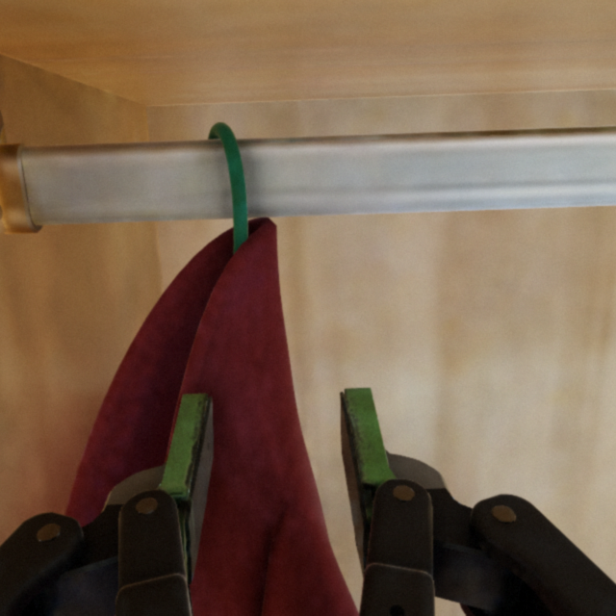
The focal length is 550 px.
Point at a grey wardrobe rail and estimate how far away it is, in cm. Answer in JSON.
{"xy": [277, 162], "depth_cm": 20.2}
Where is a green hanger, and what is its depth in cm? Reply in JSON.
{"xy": [235, 166], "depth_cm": 18.5}
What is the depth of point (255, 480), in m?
0.17
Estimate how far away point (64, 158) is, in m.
0.20
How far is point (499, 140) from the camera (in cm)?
20.1
